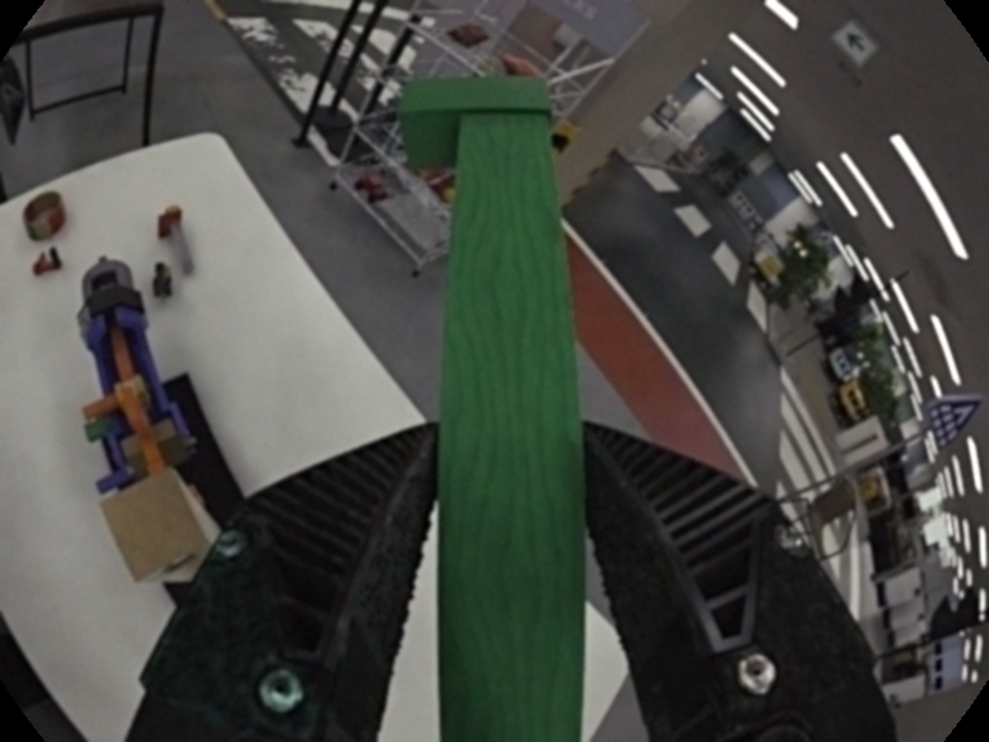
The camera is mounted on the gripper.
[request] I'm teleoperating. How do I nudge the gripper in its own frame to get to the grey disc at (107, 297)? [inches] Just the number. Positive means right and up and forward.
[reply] [-13.4, 0.9, 6.0]
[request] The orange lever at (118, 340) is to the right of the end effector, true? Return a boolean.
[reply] false
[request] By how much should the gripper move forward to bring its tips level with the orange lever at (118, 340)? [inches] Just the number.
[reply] 6.1
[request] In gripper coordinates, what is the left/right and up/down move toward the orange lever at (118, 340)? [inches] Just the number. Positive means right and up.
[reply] [-13.5, -0.8]
